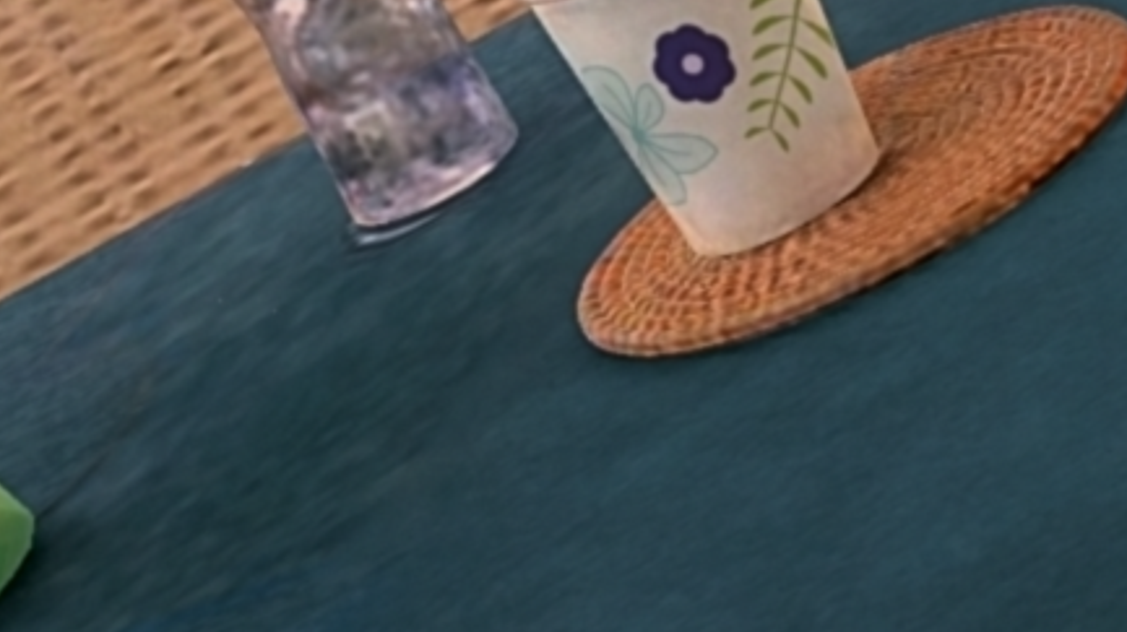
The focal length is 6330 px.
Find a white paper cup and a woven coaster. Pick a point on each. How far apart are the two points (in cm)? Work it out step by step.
White paper cup: pixel (730, 102), depth ~ 154.2 cm
Woven coaster: pixel (930, 107), depth ~ 158.9 cm
Offset across the image ~ 5.2 cm
Depth offset = 158.9 - 154.2 = 4.7 cm
Total distance = sqrt(offset across the image**2 + depth offset**2) = sqrt(5.2**2 + 4.7**2) = 7.0 cm
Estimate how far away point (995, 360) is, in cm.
142.2
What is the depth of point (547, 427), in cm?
153.6
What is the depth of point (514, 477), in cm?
151.5
